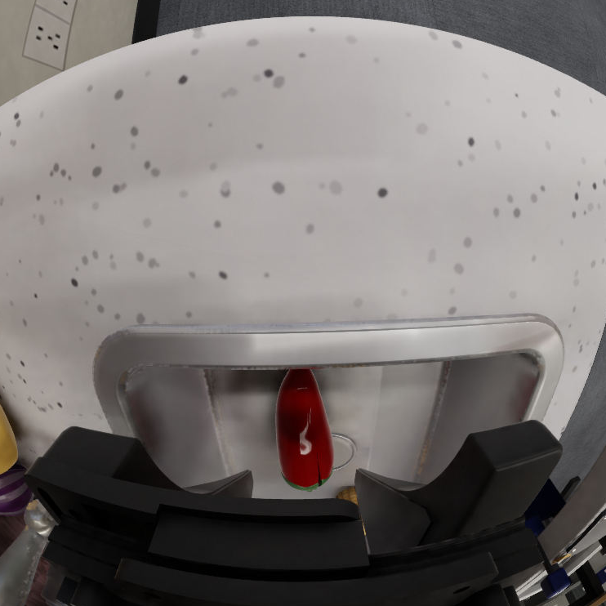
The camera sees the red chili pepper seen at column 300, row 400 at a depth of 14.4 cm.
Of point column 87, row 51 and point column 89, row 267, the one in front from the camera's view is point column 89, row 267.
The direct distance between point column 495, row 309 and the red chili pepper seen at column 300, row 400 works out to 9.7 cm.
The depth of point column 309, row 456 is 14.6 cm.
